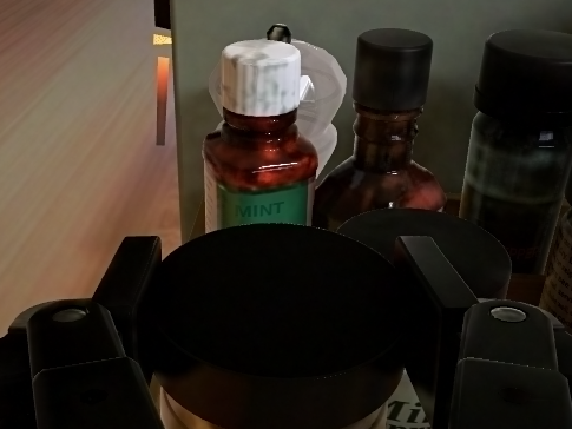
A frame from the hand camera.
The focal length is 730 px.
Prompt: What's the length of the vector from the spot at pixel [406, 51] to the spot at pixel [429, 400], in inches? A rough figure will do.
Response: 6 inches

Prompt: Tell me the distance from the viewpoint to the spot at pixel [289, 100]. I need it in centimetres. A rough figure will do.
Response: 25 centimetres

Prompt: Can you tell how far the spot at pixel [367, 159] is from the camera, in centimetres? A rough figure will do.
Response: 26 centimetres

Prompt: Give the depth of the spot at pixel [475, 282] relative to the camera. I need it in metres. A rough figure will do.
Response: 0.19 metres

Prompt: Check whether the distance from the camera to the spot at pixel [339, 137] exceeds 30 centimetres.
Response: Yes

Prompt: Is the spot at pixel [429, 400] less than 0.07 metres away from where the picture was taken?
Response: No

